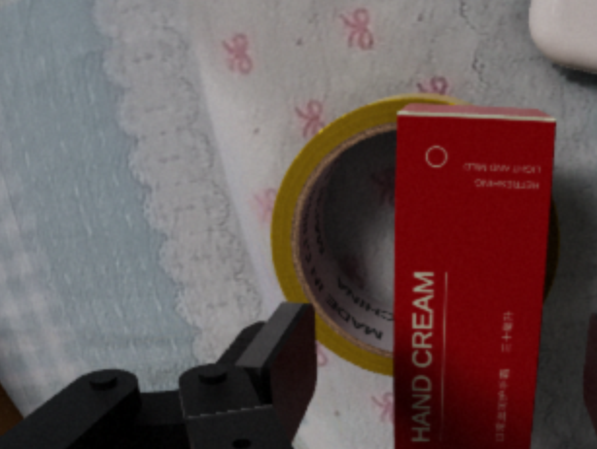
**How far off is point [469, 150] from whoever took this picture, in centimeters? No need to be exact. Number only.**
16

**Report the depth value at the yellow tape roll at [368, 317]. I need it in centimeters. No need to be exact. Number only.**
24

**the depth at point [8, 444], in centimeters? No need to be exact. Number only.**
9

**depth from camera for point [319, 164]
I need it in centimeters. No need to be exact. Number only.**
21

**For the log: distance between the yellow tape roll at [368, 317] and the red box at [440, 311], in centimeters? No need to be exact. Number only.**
7

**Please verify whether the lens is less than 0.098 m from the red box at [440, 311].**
No

